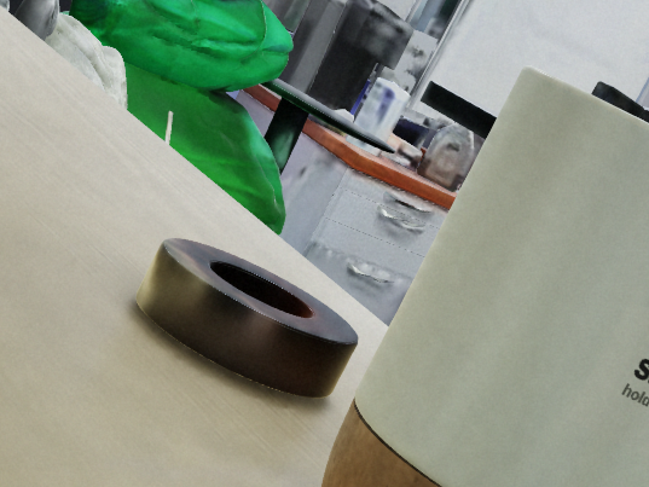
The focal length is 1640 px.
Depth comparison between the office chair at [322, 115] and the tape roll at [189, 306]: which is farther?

office chair

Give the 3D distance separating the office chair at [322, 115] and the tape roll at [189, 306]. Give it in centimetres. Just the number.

193.1

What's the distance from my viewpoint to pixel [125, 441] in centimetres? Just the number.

36.4

